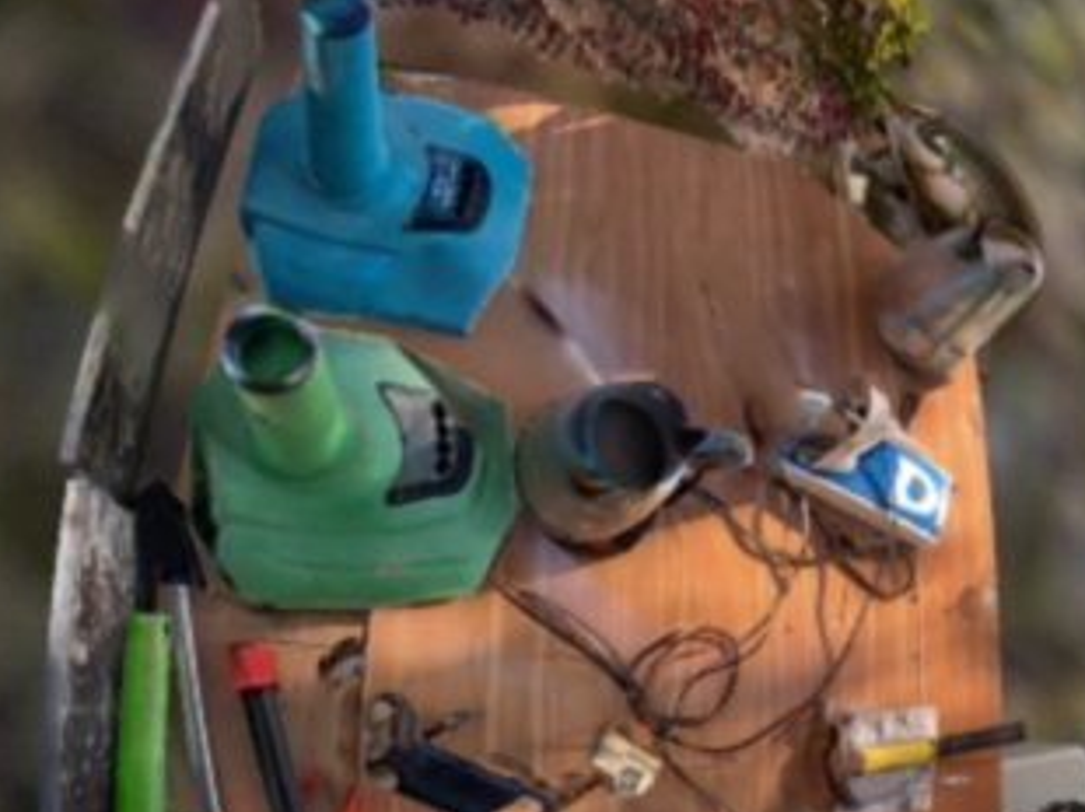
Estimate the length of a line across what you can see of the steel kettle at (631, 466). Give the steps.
Real size ≈ 14.2 cm
Opposite edges: (591, 386), (653, 510)
Size in the image = √((653 − 591)² + (510 − 386)²) = 139 px
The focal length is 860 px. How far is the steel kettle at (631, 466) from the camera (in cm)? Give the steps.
Distance from the camera = focal length × real size / size in the image = 860 × 14.2 / 139 = 87.9 cm
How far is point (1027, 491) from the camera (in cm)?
185.1
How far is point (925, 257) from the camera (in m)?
1.13
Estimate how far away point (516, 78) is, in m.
1.76
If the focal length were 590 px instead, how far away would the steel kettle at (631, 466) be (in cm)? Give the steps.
Distance from the camera = focal length × real size / size in the image = 590 × 14.2 / 139 = 60.3 cm
